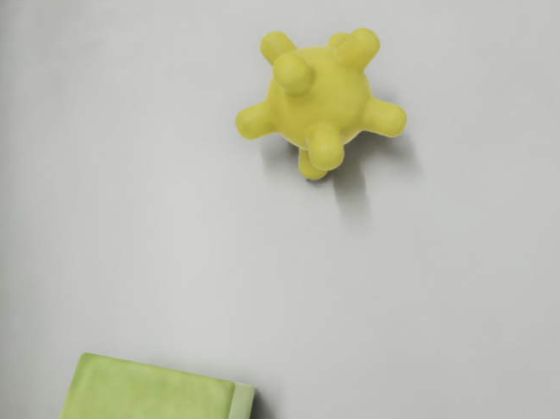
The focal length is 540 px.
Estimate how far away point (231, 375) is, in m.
0.230
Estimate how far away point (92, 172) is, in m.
0.273
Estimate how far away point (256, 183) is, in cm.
26.8
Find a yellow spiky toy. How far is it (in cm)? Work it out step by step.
Location: (315, 78)
Edges: (235, 126), (368, 78)
Size in the image = sqrt((368 - 235)^2 + (126 - 78)^2) = 141 px
Real size ≈ 6.2 cm
Depth = focal length * real size / size in the image = 540 * 6.2 / 141 = 23.7 cm
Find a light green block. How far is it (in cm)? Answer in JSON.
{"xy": [121, 418], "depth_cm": 17.6}
